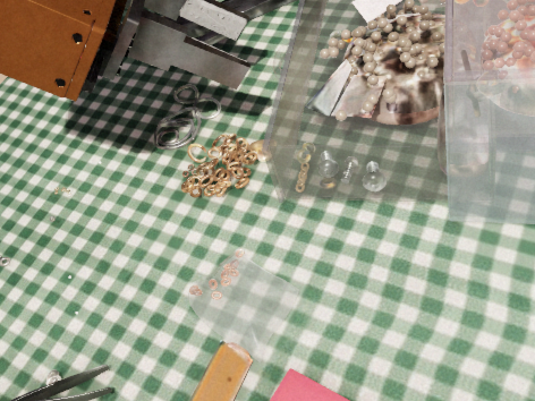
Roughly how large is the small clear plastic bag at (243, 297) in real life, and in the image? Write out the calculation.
True size ~ 4.0 cm
Edge pixels: (217, 334), (264, 269)
Size in pixels = sqrt((264 - 217)**2 + (334 - 269)**2) = 80 px
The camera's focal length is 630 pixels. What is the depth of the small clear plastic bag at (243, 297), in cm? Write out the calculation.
Depth = focal length * true size / size in pixels = 630 * 4.0 / 80 = 31.5 cm
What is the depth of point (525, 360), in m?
0.25
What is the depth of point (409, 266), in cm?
29.8
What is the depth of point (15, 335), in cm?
34.4
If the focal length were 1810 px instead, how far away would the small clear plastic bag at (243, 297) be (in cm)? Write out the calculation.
Depth = focal length * true size / size in pixels = 1810 * 4.0 / 80 = 90.5 cm
